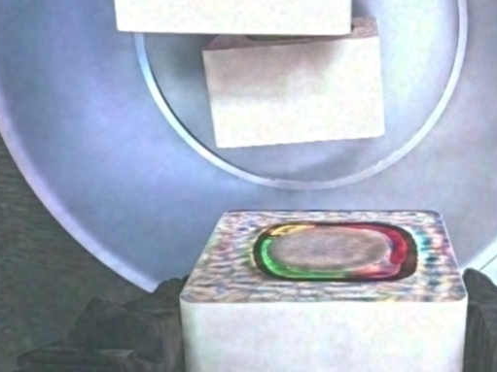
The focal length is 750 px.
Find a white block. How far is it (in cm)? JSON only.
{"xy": [372, 300], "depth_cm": 9.6}
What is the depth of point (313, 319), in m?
0.096
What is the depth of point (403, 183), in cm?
19.6
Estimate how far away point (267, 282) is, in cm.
10.1
